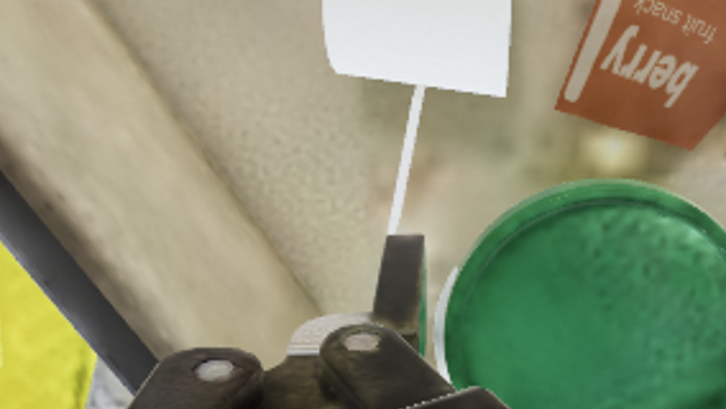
**Question:** How far away does the spot at pixel (581, 333) sit from the point where this was shot?
**Answer:** Estimated at 23.8 cm.

**Question:** Along the viewing direction, how far away is the small reddish-brown package at (630, 65)?
**Answer:** 27.3 cm from the camera.

**Question:** Need depth of the spot at pixel (402, 85) from the camera.
**Answer:** Estimated at 28.7 cm.

